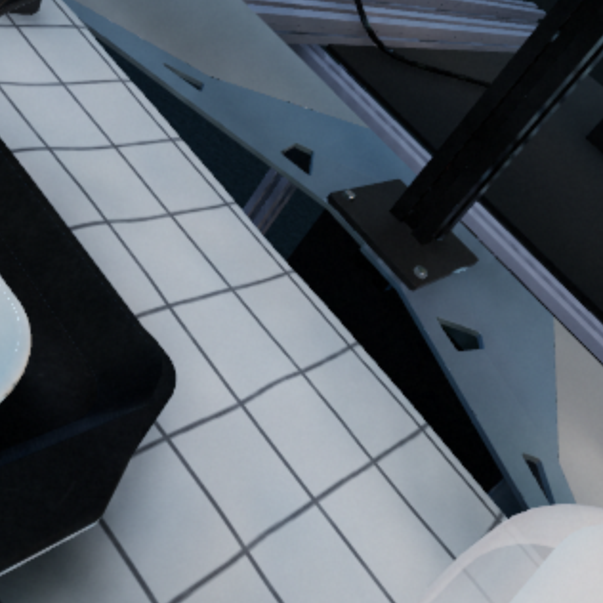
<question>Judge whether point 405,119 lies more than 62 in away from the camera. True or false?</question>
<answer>False.</answer>
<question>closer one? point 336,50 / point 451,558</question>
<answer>point 451,558</answer>
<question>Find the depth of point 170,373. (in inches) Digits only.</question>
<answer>11.0</answer>
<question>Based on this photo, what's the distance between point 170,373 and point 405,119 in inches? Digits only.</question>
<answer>20.4</answer>
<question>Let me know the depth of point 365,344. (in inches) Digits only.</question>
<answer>38.2</answer>
